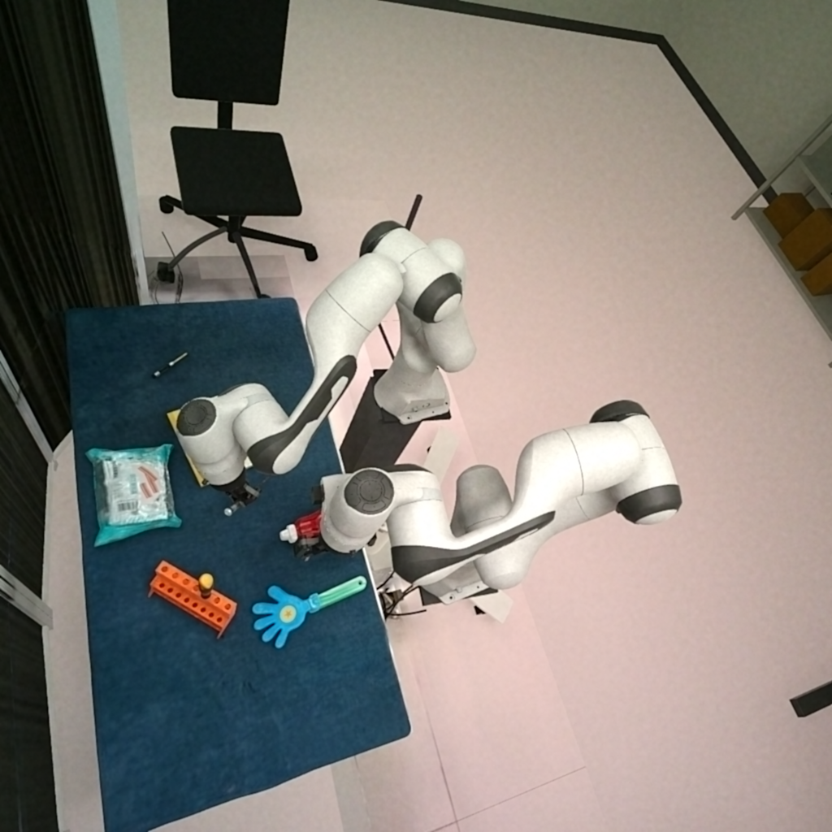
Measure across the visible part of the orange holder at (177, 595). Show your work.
Real size ~ 17.9 cm
Edges: (155, 577), (228, 622)
Apparent size = sqrt((228 - 155)**2 + (622 - 577)**2) = 86 px
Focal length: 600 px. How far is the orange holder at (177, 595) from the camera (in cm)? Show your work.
Depth = focal length * real size / apparent size = 600 * 17.9 / 86 = 124.9 cm
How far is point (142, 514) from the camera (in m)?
1.315
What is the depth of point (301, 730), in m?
1.244
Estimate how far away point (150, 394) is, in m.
1.496
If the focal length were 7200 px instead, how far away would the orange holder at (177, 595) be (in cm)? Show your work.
Depth = focal length * real size / apparent size = 7200 * 17.9 / 86 = 1498.6 cm
